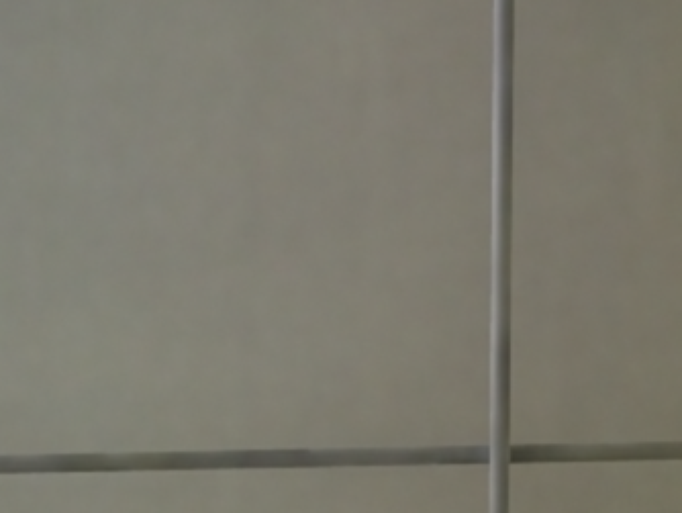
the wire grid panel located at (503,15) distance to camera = 3.6 inches
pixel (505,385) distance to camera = 3.7 inches
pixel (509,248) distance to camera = 3.7 inches
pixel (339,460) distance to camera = 3.7 inches
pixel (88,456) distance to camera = 3.7 inches
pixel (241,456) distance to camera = 3.7 inches
